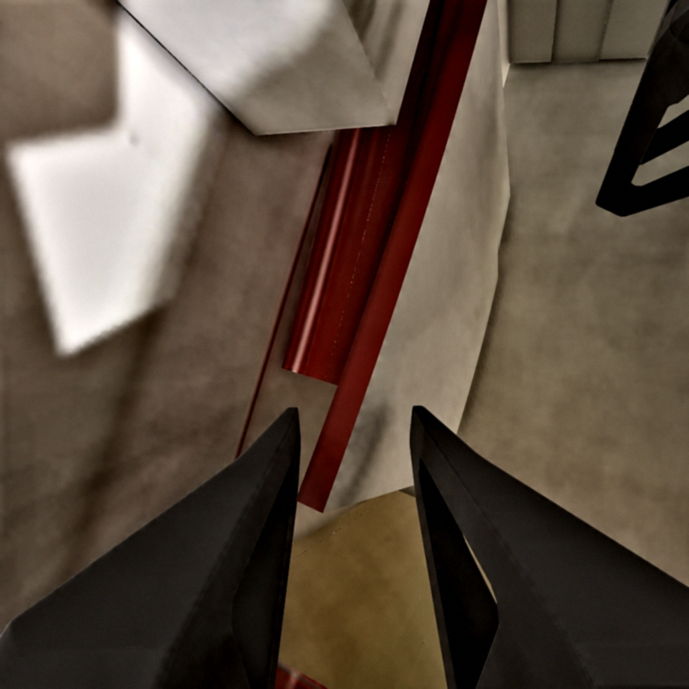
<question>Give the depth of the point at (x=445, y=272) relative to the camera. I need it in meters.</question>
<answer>approximately 0.142 m</answer>
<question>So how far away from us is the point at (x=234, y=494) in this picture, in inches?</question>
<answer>approximately 2.6 in</answer>
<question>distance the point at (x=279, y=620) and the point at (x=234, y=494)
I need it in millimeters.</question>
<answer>approximately 43 mm</answer>
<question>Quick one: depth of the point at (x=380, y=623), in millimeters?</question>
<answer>approximately 138 mm</answer>
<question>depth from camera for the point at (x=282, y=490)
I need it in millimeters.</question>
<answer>approximately 100 mm</answer>
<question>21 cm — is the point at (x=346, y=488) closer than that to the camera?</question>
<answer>yep</answer>
